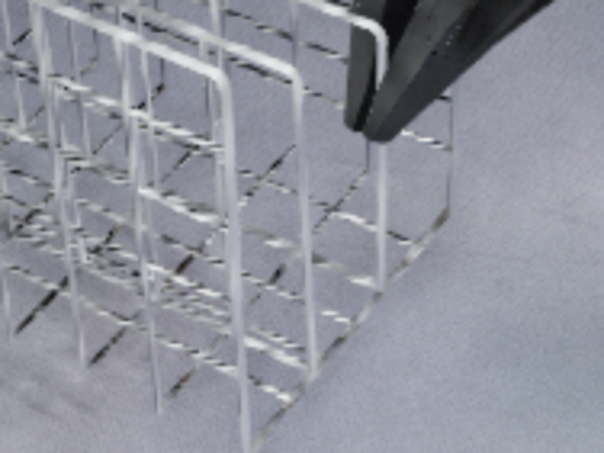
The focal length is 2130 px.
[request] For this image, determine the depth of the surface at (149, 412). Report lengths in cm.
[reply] 69.4 centimeters.
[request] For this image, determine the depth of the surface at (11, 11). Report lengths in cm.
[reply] 83.7 centimeters.
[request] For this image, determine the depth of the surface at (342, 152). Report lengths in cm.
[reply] 77.7 centimeters.
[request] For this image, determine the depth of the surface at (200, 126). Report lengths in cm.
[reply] 78.9 centimeters.
